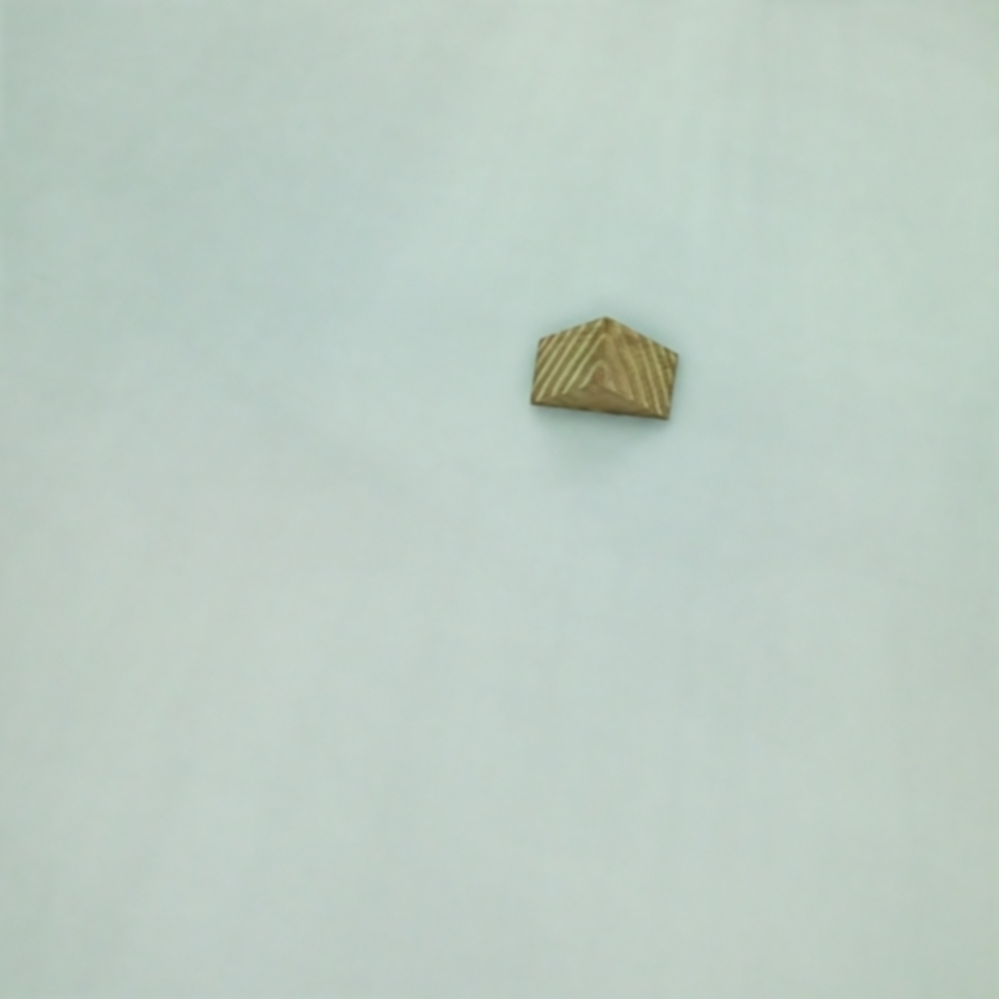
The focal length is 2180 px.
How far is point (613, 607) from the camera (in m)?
0.706
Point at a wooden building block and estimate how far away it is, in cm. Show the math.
Pixel: (609, 383)
Edge pixels: (536, 357), (676, 372)
Apparent span = √((676 − 536)² + (372 − 357)²) = 141 px
Actual span ≈ 4.7 cm
Depth = focal length × actual span ÷ apparent span = 2180 × 4.7 ÷ 141 = 72.7 cm
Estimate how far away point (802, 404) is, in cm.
72.6
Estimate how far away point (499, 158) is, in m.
0.768
